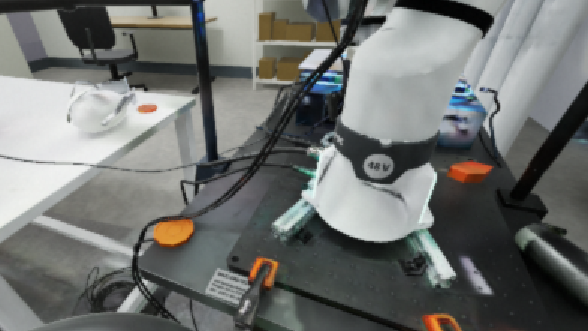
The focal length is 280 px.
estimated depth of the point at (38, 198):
46 centimeters
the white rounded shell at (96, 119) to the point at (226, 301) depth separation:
32 centimeters
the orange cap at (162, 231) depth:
41 centimeters
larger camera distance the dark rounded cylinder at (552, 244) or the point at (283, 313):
the dark rounded cylinder at (552, 244)
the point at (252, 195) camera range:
53 centimeters
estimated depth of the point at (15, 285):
100 centimeters
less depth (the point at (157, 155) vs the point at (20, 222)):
the point at (20, 222)
